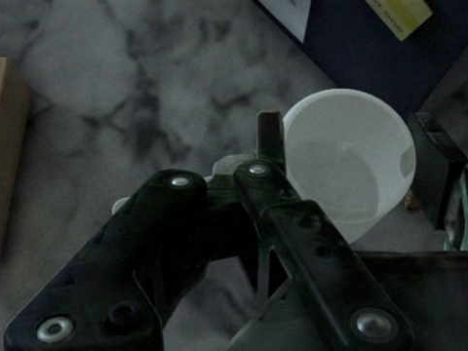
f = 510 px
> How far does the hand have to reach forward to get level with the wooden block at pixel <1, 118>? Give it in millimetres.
21 millimetres
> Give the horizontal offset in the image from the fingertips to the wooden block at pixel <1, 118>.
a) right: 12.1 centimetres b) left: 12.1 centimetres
b) left: 12.1 centimetres
